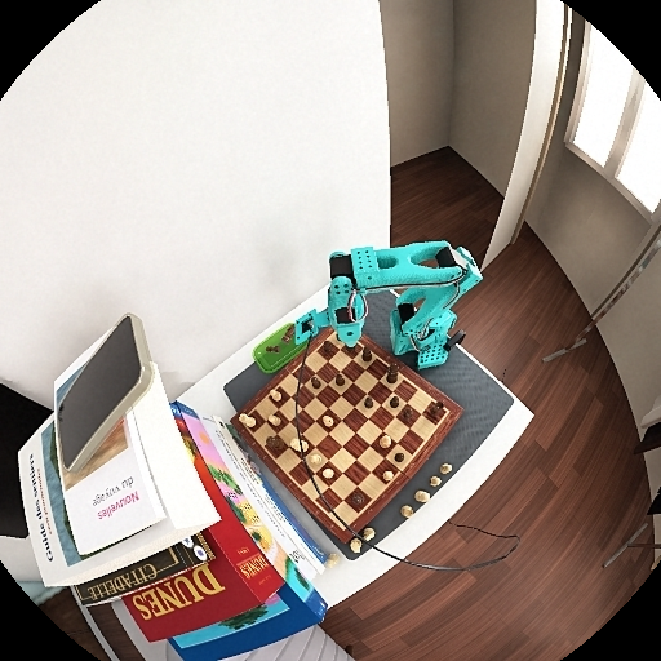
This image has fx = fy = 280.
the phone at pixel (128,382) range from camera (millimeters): 136
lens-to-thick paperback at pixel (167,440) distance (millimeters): 180
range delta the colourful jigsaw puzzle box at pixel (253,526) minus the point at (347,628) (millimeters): -406
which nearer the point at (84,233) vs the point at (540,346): point at (84,233)
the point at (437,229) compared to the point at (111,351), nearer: point at (111,351)
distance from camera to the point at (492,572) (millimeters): 705
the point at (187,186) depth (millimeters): 286
